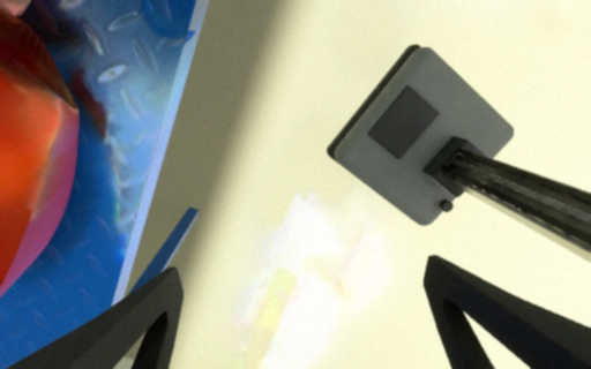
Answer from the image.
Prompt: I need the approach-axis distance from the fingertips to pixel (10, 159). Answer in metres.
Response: 0.106 metres

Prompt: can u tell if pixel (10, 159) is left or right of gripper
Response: left

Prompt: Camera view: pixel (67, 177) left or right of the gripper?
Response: left

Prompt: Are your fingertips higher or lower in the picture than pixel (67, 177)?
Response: lower

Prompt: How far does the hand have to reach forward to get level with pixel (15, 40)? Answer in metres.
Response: 0.152 metres

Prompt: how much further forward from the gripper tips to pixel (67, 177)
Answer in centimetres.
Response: 17.4 centimetres

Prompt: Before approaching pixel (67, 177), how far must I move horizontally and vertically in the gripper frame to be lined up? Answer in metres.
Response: left: 0.203 metres, down: 0.044 metres

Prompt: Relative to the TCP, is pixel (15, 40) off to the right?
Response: nope

